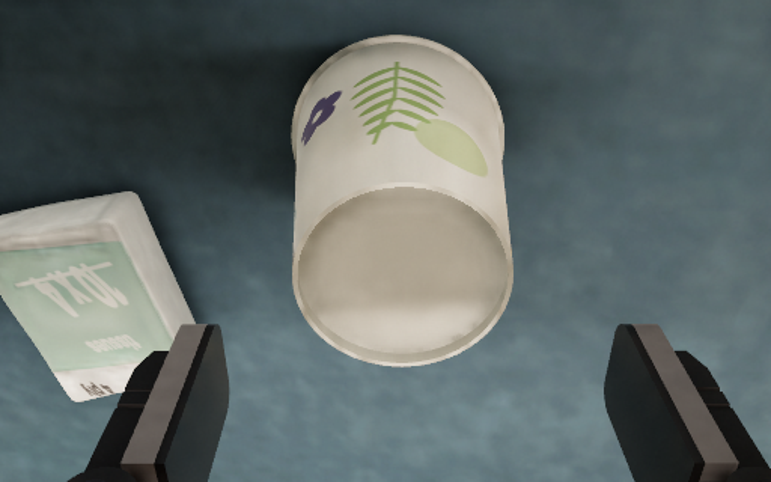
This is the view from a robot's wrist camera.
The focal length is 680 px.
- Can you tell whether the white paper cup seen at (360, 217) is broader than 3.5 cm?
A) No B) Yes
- B)
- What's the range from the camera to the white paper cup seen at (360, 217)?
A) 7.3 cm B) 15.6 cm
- B)
